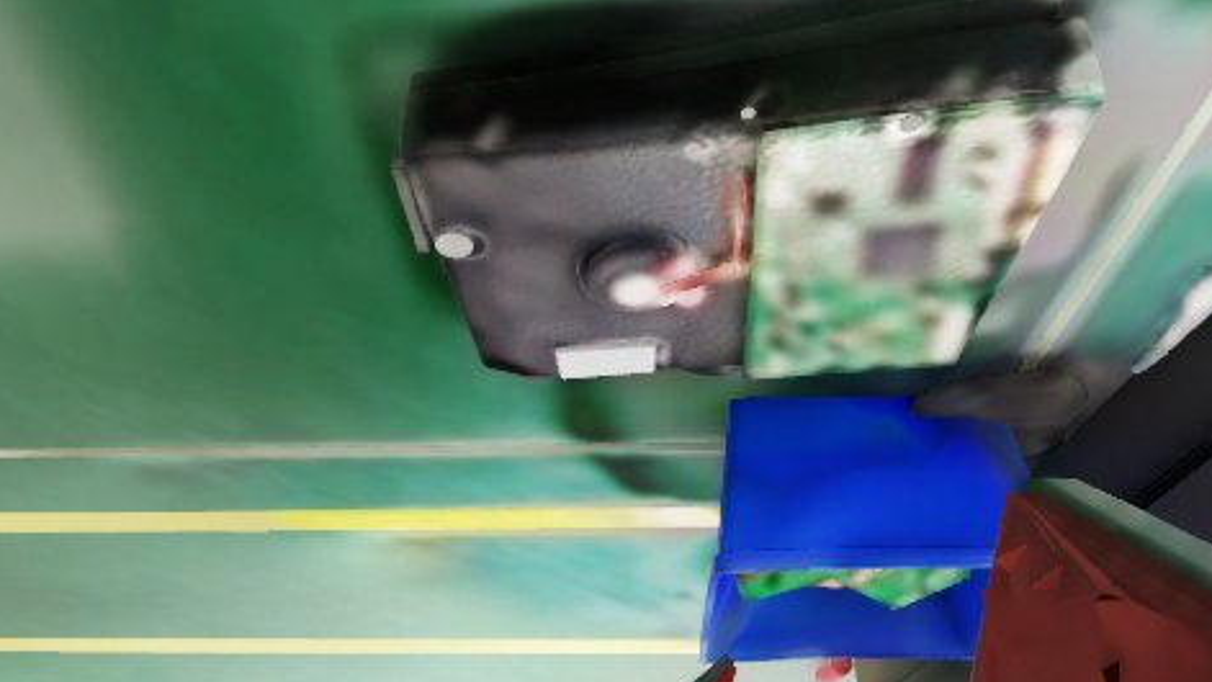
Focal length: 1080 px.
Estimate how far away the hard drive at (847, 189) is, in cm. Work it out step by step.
True size ≈ 14.6 cm
Edges: (440, 261), (1077, 149)
Size in pixels = sqrt((1077 - 440)^2 + (261 - 149)^2) = 647 px
Distance = focal length * true size / size in pixels = 1080 * 14.6 / 647 = 24.4 cm
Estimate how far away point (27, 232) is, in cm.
31.0
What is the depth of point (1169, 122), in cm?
26.2
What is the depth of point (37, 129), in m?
0.275
